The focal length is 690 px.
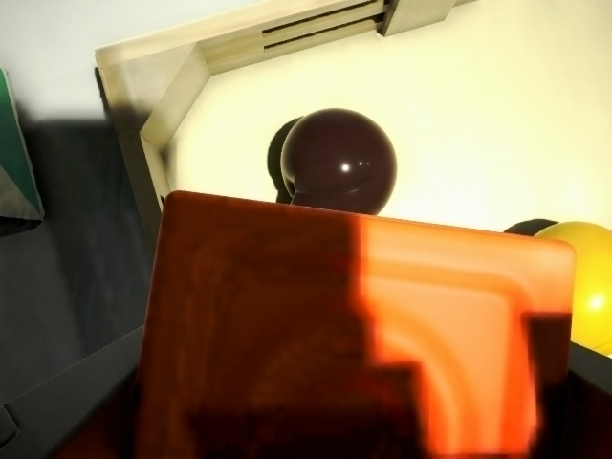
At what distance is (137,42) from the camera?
27.4 centimetres

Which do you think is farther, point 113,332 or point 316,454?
point 113,332

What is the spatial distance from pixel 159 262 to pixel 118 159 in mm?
252

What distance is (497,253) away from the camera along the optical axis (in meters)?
0.086

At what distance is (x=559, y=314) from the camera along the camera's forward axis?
8.5 cm

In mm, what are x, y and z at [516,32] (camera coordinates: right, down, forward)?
(101, -94, 329)

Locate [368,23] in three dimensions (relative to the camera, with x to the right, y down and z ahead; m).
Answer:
(0.029, -0.095, 0.318)

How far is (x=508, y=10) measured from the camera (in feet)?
1.081

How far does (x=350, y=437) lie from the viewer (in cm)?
8.3

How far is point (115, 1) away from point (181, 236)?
0.278 m

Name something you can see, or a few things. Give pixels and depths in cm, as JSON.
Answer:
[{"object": "dark fruit", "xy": [320, 145], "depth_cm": 27.2}]

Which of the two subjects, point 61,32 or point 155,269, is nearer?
point 155,269

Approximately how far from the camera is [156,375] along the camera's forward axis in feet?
0.270

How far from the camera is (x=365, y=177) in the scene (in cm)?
27.3

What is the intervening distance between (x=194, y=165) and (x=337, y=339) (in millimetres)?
246

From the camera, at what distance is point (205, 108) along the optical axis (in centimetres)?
32.2

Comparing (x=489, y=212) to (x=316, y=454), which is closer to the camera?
(x=316, y=454)
